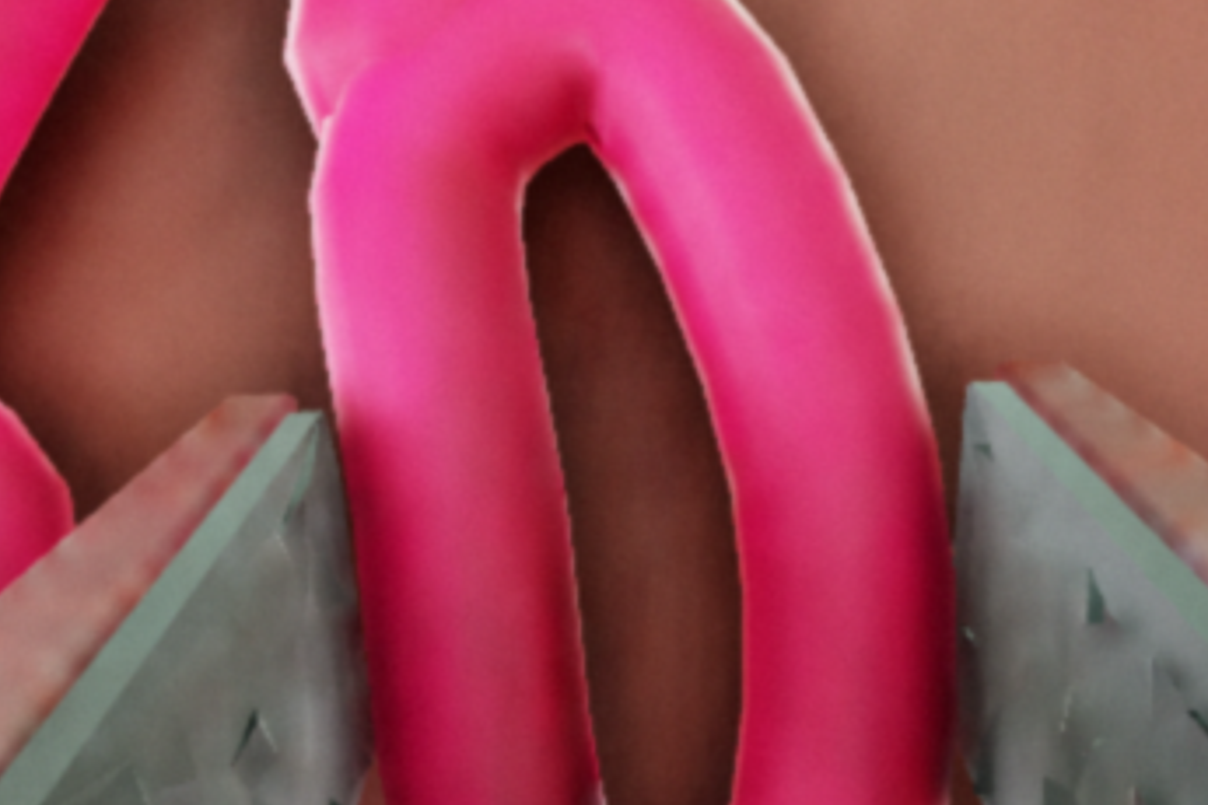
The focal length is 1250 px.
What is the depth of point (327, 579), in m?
0.072
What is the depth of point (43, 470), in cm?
7.9
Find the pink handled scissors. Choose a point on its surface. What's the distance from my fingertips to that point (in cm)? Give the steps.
Where the fingertips would meet: pixel (654, 571), depth: about 8.1 cm
Pink handled scissors: pixel (575, 47), depth: about 7.7 cm
Forward = object depth - fingertip depth = 7.7 - 8.1 = -0.4 cm
Right of the fingertips: about -0.5 cm
Down from the fingertips: about -3.2 cm
Distance = sqrt(forward^2 + right^2 + down^2) = sqrt((-0.4)^2 + (-0.5)^2 + (-3.2)^2) = 3.3 cm
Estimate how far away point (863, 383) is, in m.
0.075
